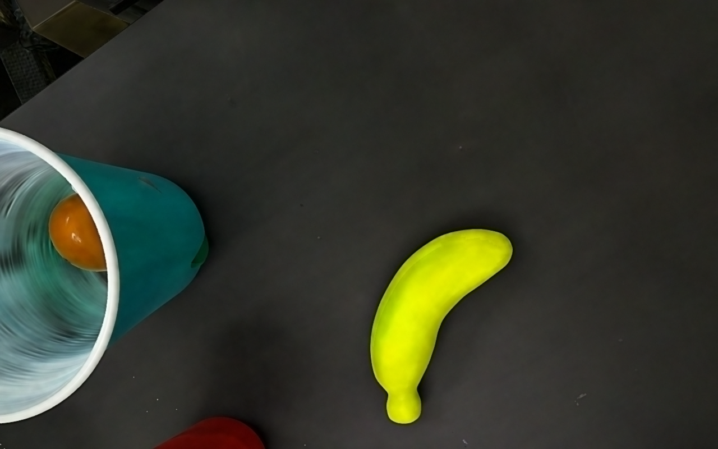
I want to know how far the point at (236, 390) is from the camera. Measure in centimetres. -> 33.1
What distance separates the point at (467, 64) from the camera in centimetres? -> 30.0
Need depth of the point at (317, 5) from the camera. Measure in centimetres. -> 30.8
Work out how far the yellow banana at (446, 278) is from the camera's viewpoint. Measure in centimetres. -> 28.2
